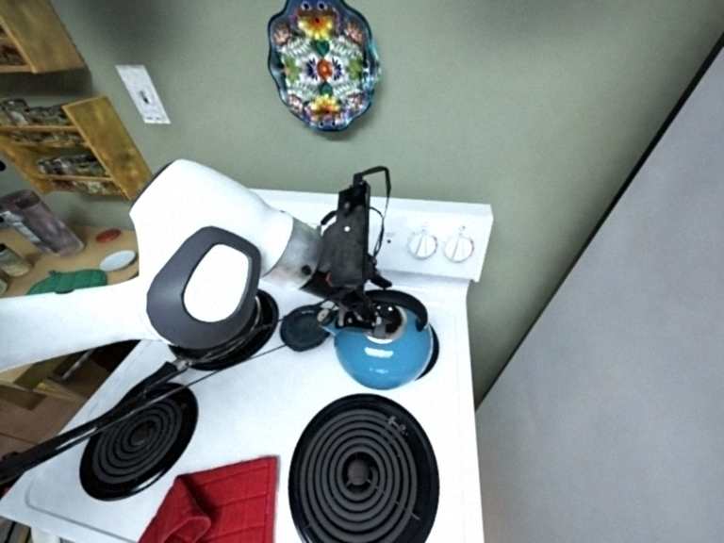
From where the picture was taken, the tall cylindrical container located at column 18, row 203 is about 0.772 metres away.
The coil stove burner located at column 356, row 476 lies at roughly 0.442 metres from the camera.
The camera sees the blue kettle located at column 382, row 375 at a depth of 0.482 metres.
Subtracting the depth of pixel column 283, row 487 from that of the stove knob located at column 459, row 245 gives 0.102 metres.
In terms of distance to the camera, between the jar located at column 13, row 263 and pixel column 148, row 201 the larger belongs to the jar located at column 13, row 263.
